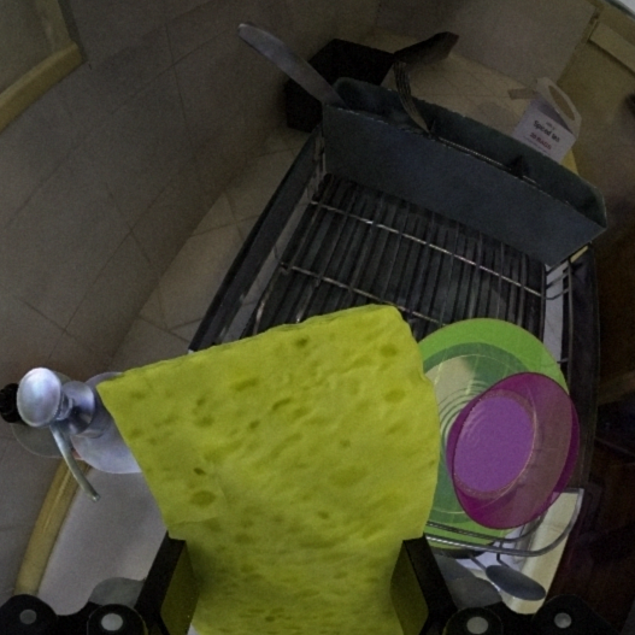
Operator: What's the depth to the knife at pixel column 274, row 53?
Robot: 23.2 centimeters, roughly.
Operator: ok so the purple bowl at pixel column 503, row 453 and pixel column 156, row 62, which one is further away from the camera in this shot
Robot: the purple bowl at pixel column 503, row 453
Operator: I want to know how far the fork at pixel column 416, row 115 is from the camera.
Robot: It's about 25.3 centimeters away.
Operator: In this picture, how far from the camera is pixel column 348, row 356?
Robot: About 6.9 centimeters from the camera.
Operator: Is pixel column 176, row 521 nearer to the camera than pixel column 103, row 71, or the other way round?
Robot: Pixel column 176, row 521 sits closer.
